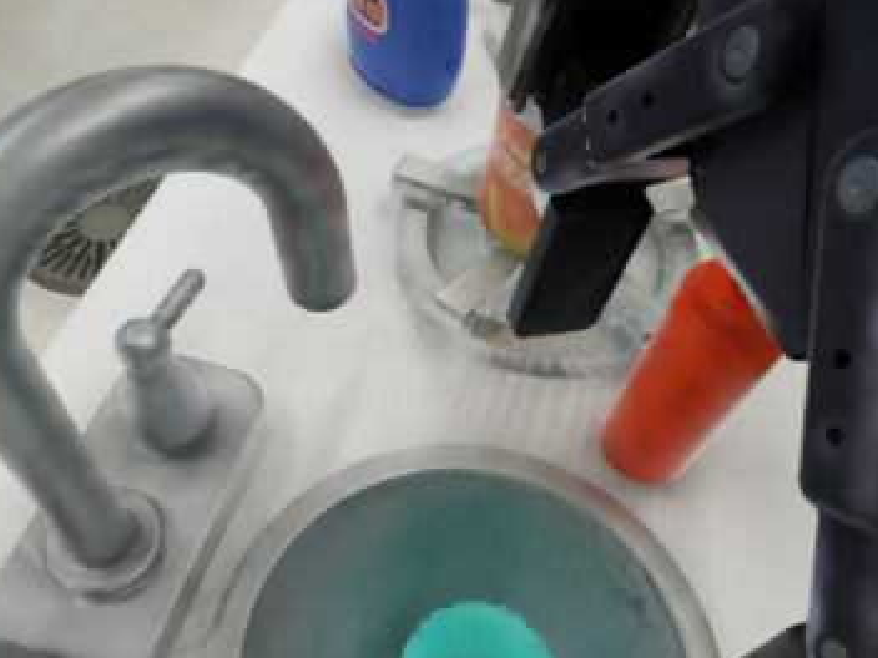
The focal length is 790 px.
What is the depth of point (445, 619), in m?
0.263
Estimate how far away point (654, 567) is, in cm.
27.2
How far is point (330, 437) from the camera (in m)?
0.297
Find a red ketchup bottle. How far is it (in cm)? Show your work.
Location: (647, 444)
Opposite edges: (629, 374), (720, 426)
Span in the image = √((720 − 629)² + (426 − 374)²) = 105 px
Actual span ≈ 3.3 cm
Depth = focal length × actual span / span in the image = 790 × 3.3 / 105 = 24.8 cm
